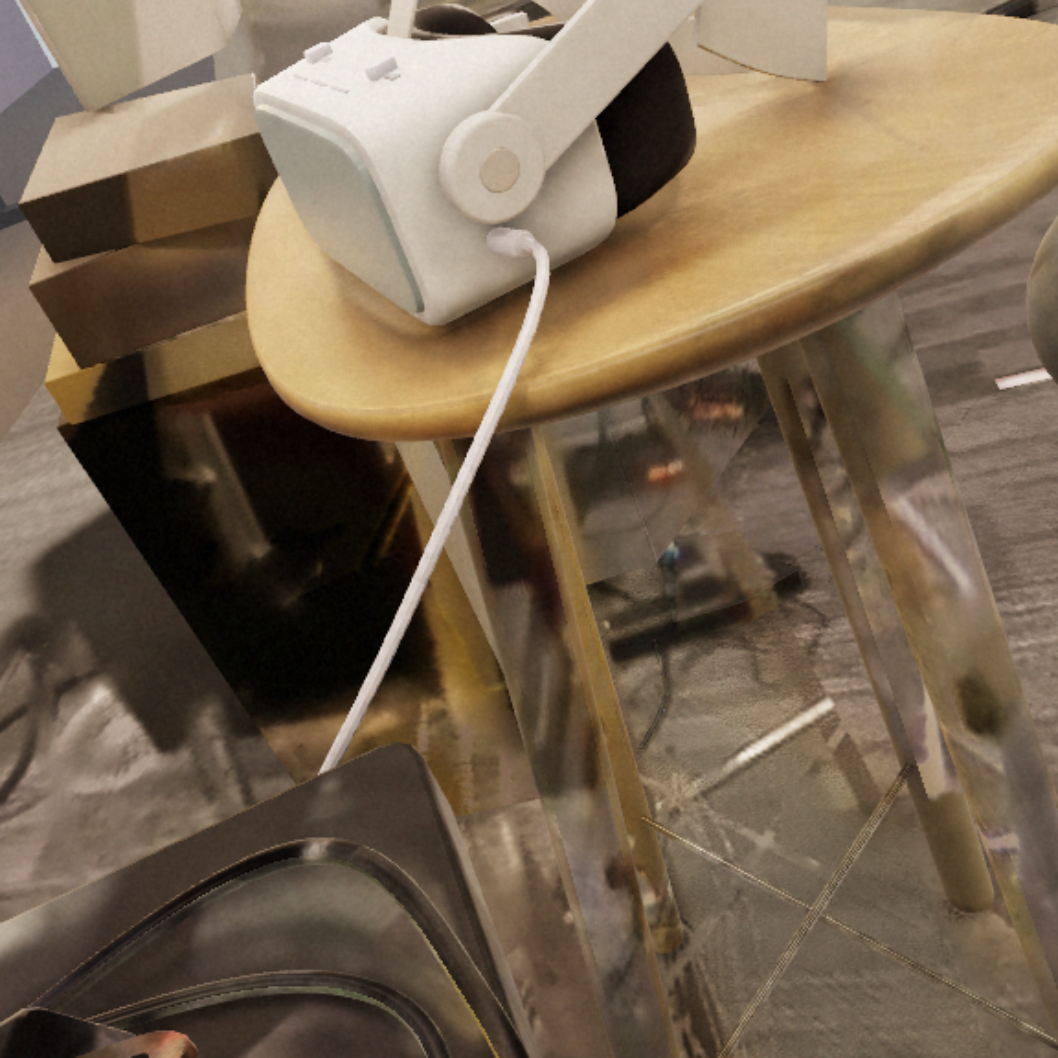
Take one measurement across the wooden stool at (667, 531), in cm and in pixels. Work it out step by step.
Actual span ≈ 20.4 cm
Edge pixels: (462, 531), (973, 531)
Span in pixels = 973 − 462 = 511 px
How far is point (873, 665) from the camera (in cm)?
74.6
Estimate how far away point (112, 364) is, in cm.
84.7
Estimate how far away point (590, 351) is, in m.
0.317
